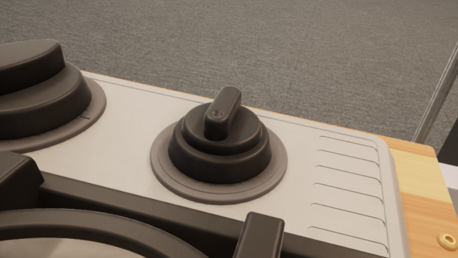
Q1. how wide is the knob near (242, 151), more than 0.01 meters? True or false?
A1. true

